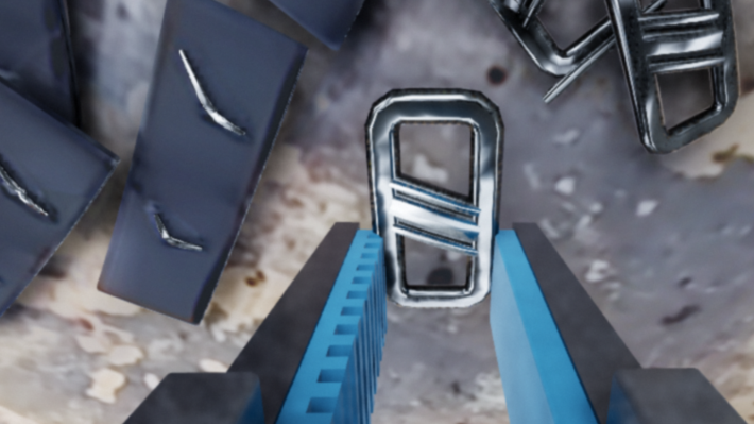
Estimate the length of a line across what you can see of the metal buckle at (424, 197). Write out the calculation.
Real size ≈ 1.8 cm
Opposite edges: (369, 197), (500, 197)
Size in the image = 500 − 369 = 131 px
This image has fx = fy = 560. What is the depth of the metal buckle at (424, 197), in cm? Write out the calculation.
Distance from the camera = focal length × real size / size in the image = 560 × 1.8 / 131 = 7.7 cm
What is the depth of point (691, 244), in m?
0.112
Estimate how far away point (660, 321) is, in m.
0.124
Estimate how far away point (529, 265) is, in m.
0.070
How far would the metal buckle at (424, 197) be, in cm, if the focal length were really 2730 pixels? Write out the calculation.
Distance from the camera = focal length × real size / size in the image = 2730 × 1.8 / 131 = 37.5 cm
